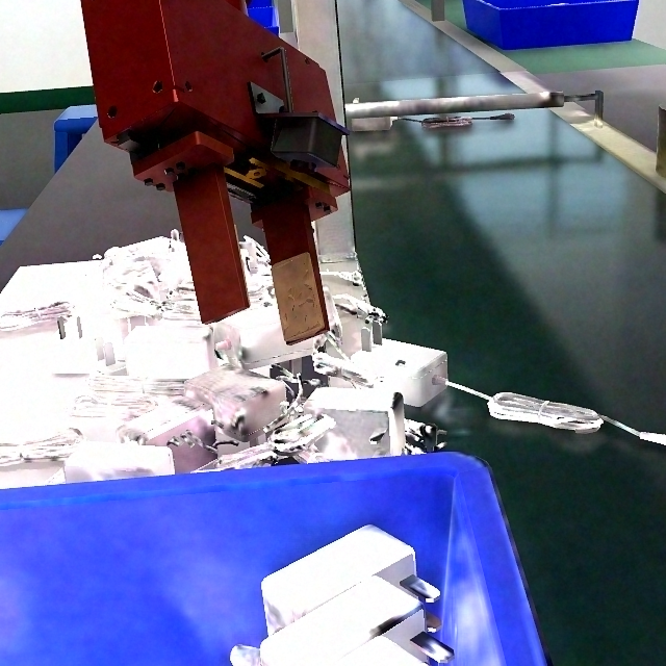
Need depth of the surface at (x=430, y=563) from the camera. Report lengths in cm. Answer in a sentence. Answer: From the lens, the surface at (x=430, y=563) is about 40.7 cm away.
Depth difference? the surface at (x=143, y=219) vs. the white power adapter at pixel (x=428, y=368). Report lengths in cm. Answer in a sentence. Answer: In this image, the surface at (x=143, y=219) is behind the white power adapter at pixel (x=428, y=368) by roughly 48.8 cm.
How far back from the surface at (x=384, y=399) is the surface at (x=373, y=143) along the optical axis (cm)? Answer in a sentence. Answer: Measured from the camera, the surface at (x=373, y=143) sits behind the surface at (x=384, y=399) by 79.2 cm.
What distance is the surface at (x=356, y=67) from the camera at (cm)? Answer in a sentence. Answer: The estimated depth of the surface at (x=356, y=67) from the camera is 202.1 cm.
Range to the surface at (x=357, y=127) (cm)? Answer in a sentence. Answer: The distance from the camera to the surface at (x=357, y=127) comes out to 145.8 cm.
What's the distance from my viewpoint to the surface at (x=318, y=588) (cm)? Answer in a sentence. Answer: The surface at (x=318, y=588) is at a depth of 36.9 cm.
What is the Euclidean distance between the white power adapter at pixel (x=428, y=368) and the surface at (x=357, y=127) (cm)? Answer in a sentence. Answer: Between the white power adapter at pixel (x=428, y=368) and the surface at (x=357, y=127), the distance is 85.3 cm.
